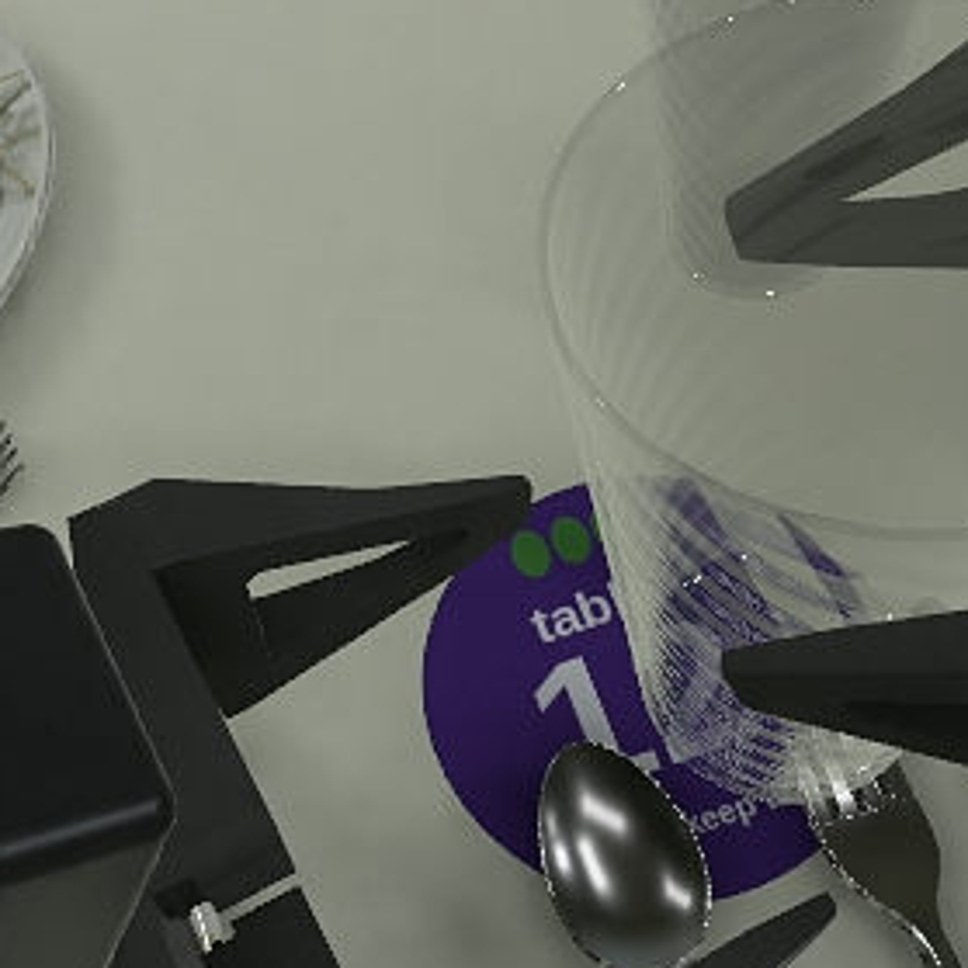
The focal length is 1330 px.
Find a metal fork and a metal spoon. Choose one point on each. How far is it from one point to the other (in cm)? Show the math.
Metal fork: at (907, 879), depth ≈ 32.2 cm
Metal spoon: at (612, 889), depth ≈ 33.6 cm
Offset in the image plane ≈ 6.8 cm
Depth offset = 33.6 - 32.2 = 1.4 cm
Straight-line distance = √(offset in the image plane² + depth offset²) = √(6.8² + 1.4²) = 6.9 cm
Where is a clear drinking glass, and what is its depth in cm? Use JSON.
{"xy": [827, 393], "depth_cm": 24.8}
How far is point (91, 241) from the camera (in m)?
0.50
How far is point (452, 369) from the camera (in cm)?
43.5
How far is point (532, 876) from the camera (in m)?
0.35
